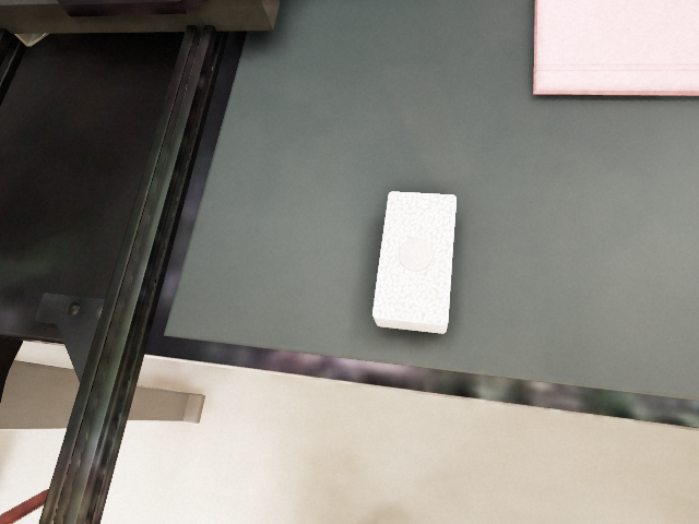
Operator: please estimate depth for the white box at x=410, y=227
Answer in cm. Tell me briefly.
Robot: Looks like 23.9 cm.
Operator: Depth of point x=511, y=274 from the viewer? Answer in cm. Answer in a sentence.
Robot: Point x=511, y=274 sits about 24.4 cm away.
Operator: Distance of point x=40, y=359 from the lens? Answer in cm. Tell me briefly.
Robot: Maybe 112.4 cm.
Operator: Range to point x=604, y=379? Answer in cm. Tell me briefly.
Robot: Roughly 22.1 cm from the viewpoint.
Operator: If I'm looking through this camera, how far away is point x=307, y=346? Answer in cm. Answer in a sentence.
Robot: That's 24.9 cm.
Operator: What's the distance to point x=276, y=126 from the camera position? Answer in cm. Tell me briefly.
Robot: Maybe 29.9 cm.
